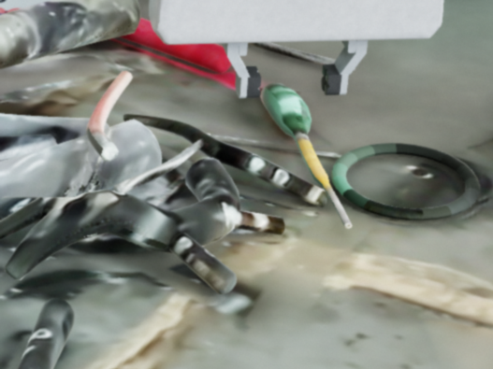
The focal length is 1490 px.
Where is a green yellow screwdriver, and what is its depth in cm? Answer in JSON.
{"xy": [296, 125], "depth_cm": 102.7}
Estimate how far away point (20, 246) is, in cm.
83.9
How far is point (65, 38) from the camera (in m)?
1.045
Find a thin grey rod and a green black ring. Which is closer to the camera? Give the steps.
Thin grey rod: pixel (278, 49), depth: about 116.4 cm
Green black ring: pixel (346, 161), depth: about 100.9 cm
Compare the depths: 100.9 < 116.4
Closer: green black ring
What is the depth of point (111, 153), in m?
0.904
